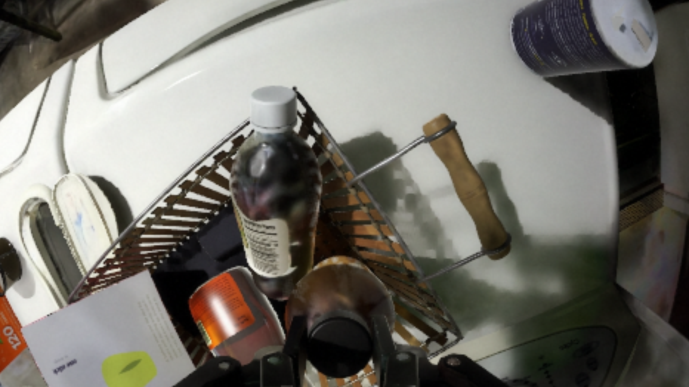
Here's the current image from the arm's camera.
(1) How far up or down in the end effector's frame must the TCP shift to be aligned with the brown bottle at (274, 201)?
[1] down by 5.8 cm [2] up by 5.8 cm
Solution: [2] up by 5.8 cm
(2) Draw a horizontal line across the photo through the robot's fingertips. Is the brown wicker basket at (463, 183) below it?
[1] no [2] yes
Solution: [1] no
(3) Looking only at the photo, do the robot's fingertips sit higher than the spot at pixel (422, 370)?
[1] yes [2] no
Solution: [1] yes
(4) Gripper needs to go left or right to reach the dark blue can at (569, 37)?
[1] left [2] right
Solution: [2] right
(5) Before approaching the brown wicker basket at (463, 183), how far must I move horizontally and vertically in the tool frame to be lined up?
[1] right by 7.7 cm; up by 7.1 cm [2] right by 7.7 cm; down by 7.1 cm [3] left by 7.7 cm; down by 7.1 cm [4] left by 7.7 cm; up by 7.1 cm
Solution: [1] right by 7.7 cm; up by 7.1 cm
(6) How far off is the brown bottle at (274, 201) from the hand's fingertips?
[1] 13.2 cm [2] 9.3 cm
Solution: [2] 9.3 cm
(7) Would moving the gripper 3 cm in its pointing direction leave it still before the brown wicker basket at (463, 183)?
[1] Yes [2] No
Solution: [1] Yes
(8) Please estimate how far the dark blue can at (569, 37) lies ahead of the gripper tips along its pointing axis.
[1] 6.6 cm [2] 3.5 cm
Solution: [1] 6.6 cm
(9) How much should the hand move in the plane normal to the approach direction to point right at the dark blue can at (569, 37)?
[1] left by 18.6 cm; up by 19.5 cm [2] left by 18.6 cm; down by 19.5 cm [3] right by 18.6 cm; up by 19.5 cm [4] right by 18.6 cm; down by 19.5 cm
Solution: [3] right by 18.6 cm; up by 19.5 cm
